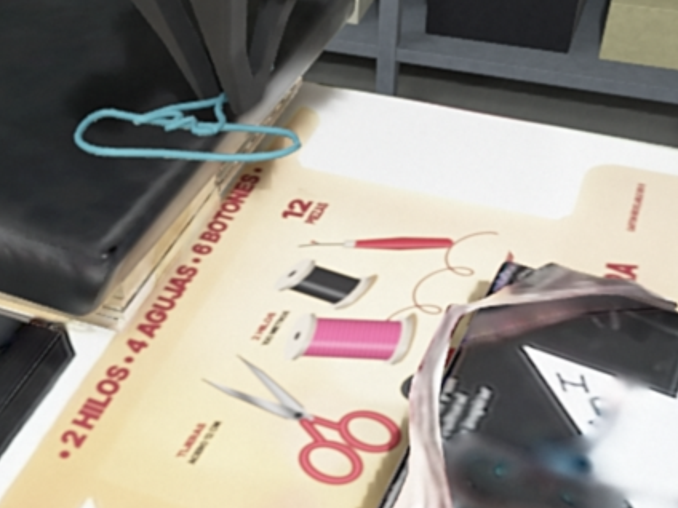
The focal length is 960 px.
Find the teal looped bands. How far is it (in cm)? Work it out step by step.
Position in the image: (210, 130)
Opposite edges: (78, 127), (271, 127)
Apparent span = 271 - 78 = 193 px
True span ≈ 7.2 cm
Depth = focal length · true span / apparent span = 960 · 7.2 / 193 = 35.8 cm
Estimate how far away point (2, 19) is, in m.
0.526
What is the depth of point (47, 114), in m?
0.444
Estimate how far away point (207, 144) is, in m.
0.423
